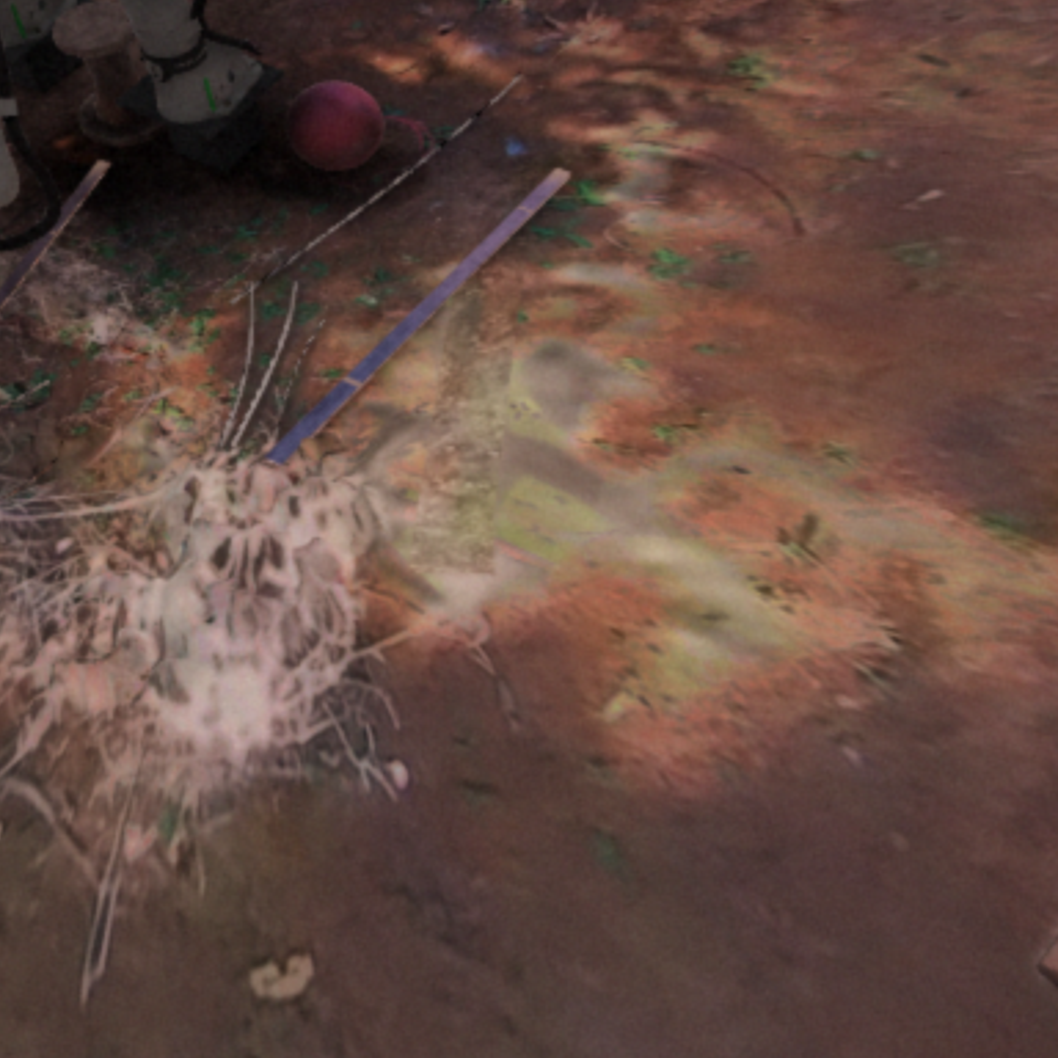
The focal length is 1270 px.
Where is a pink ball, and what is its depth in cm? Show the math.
Position in the image: (354, 125)
Edge pixels: (287, 125), (382, 125)
Span in the image = 382 - 287 = 95 px
True span ≈ 18.6 cm
Distance = focal length × true span / span in the image = 1270 × 18.6 / 95 = 248.7 cm
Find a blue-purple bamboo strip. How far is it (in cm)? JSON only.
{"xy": [420, 309], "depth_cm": 234.4}
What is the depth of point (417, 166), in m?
2.649
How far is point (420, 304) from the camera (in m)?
2.355
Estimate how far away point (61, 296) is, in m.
2.376
